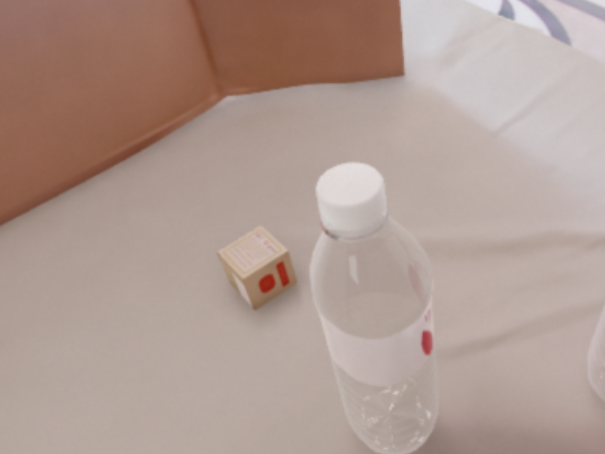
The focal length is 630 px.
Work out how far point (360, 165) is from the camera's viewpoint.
0.288m

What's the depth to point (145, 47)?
0.678m

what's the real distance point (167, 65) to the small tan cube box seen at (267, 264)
0.297m

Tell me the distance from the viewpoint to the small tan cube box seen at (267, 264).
0.515m

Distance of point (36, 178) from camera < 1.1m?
yes

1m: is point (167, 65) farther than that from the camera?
no

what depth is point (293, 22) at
0.707m

